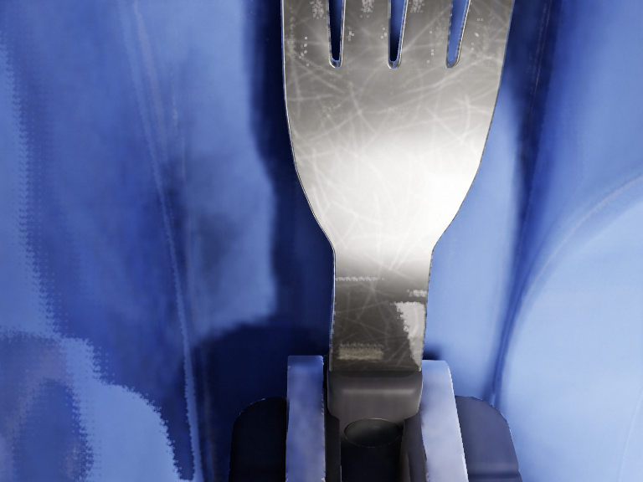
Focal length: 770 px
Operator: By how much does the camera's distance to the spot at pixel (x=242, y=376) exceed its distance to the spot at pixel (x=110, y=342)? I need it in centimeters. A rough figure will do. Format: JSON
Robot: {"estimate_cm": 4}
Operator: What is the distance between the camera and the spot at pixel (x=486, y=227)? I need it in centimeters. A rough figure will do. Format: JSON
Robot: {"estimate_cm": 10}
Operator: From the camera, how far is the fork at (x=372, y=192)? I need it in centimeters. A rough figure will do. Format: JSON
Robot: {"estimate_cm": 8}
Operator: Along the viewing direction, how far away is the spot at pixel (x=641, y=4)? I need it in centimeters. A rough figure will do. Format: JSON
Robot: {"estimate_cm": 6}
